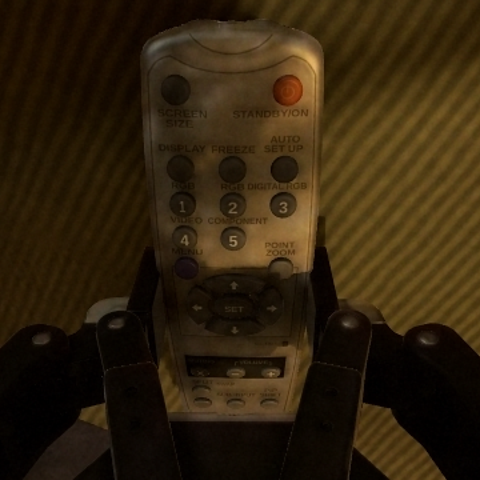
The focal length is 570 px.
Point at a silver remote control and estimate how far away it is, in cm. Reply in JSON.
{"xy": [235, 272], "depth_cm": 16.8}
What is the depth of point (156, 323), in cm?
16.3
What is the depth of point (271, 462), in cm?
11.1
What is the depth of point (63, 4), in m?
0.176
